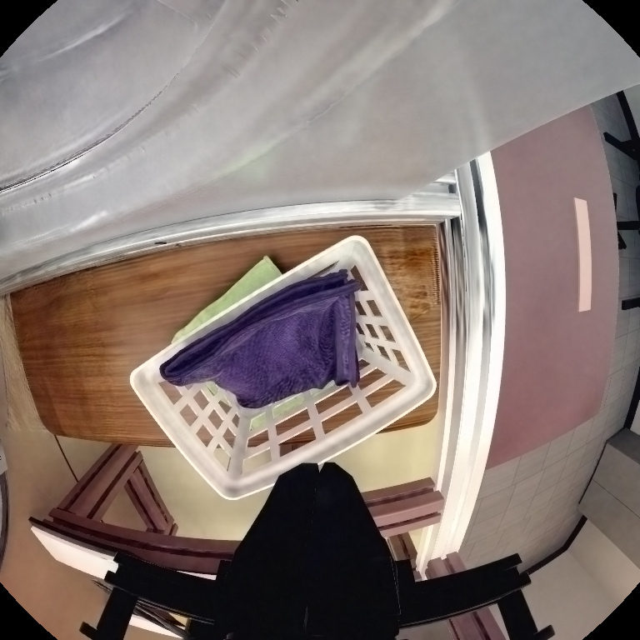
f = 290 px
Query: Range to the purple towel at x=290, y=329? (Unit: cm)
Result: around 17.4 cm
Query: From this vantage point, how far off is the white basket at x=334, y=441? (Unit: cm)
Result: around 15.6 cm
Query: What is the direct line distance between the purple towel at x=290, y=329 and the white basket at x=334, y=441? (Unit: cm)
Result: around 7.2 cm
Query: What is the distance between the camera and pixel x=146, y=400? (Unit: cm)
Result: around 13.4 cm
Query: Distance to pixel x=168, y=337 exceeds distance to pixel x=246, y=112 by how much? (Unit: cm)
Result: around 14.0 cm
